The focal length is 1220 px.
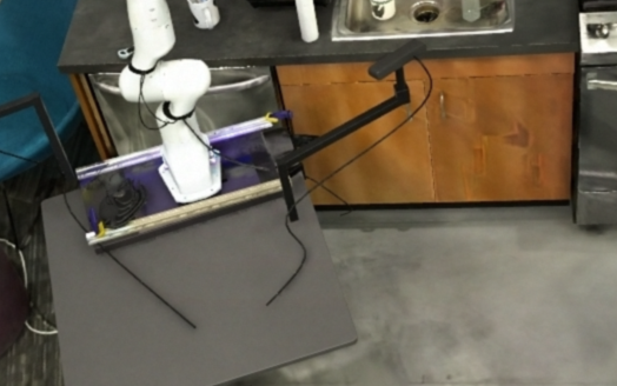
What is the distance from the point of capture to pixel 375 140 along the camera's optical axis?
403.2cm

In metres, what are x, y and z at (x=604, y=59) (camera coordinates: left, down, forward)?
(-0.849, -0.383, 3.518)

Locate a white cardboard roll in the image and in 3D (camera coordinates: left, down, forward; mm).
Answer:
(307,0), at (2, -577, 3654)

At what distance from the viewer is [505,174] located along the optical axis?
4.10 m

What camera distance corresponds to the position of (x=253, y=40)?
381.4cm

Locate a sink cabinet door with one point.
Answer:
[529,121]

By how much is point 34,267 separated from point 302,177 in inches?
54.35

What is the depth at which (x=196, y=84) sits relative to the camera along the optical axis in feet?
10.84

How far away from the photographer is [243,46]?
3.80 m

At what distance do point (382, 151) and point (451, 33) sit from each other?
0.54m

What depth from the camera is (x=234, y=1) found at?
155.61 inches

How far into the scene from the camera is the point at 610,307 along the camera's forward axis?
4007 millimetres

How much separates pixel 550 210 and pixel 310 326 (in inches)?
55.61

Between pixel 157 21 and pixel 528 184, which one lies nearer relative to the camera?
pixel 157 21

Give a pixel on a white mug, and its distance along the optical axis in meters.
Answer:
(199, 11), 3.827 meters

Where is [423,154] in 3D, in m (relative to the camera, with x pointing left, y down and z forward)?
(-0.382, -0.127, 4.063)

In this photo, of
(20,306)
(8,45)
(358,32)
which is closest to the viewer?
(358,32)

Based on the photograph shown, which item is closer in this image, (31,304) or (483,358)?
(483,358)

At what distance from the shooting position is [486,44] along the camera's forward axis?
3651 mm

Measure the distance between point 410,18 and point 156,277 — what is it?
4.095 ft
